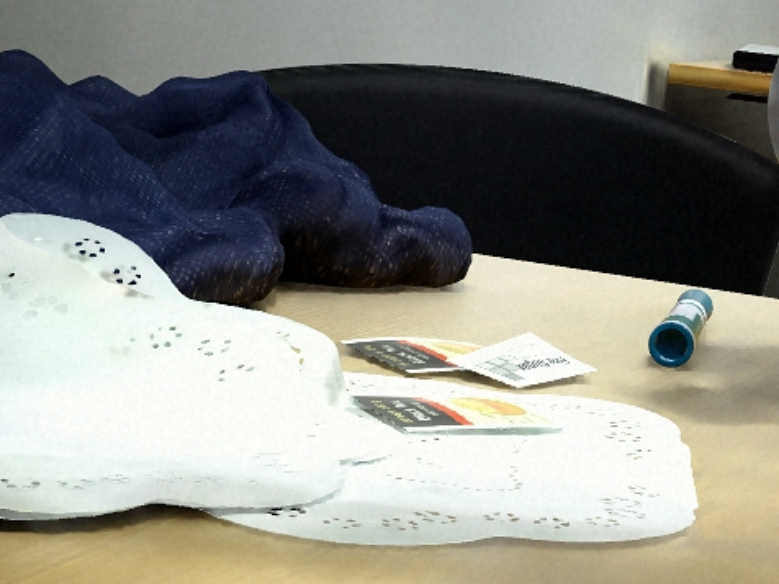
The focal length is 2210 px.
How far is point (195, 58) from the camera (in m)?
1.899
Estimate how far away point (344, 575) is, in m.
0.588
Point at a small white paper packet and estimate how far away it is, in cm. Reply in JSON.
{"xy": [501, 365], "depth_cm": 88.4}
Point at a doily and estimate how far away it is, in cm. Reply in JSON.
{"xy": [48, 386], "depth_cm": 76.3}
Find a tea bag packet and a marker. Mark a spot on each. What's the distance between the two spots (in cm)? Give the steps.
Tea bag packet: pixel (391, 354), depth ≈ 90.0 cm
Marker: pixel (675, 337), depth ≈ 95.5 cm
Offset across the image ≈ 11.9 cm
Depth offset = 95.5 − 90.0 = 5.5 cm
Straight-line distance = √(offset across the image² + depth offset²) = √(11.9² + 5.5²) = 13.1 cm
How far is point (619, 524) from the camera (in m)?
0.663
